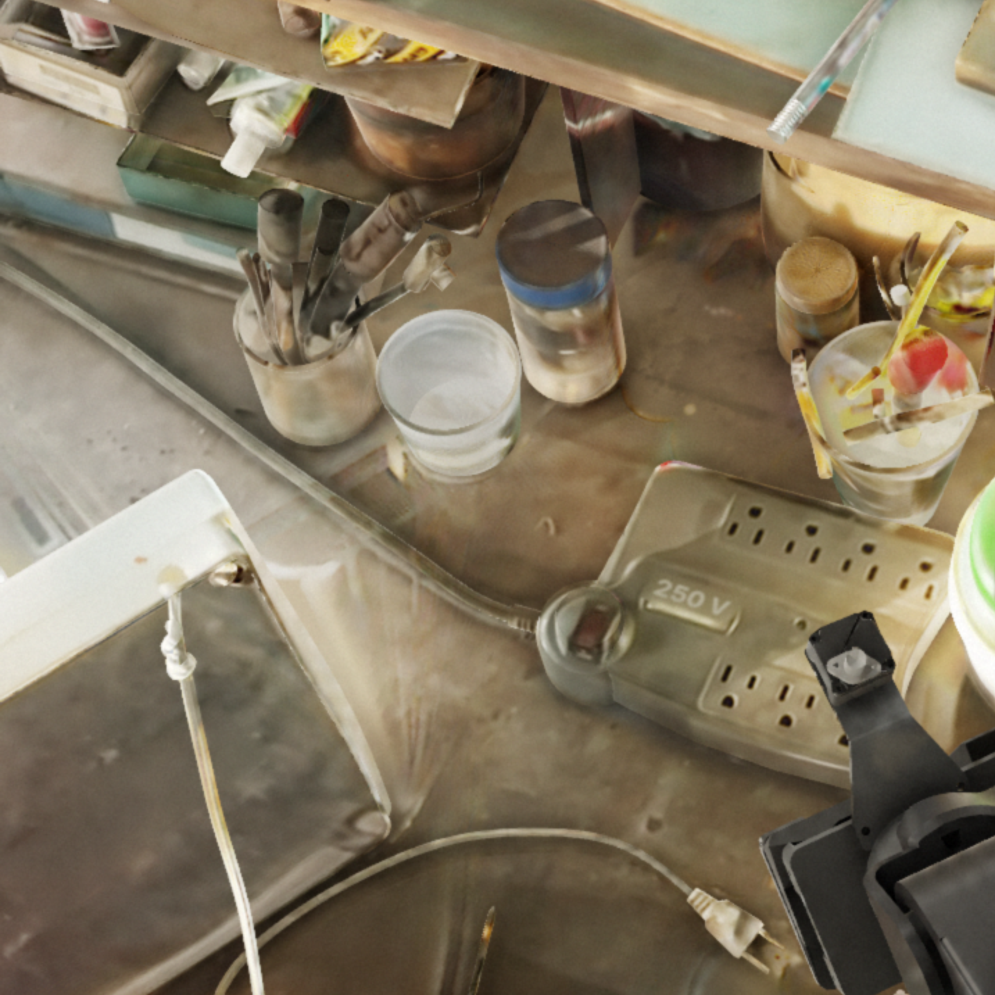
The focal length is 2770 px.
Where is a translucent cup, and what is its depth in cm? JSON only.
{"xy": [465, 386], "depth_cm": 133.5}
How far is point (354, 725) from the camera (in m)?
1.173
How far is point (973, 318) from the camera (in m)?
1.239
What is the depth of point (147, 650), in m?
1.034
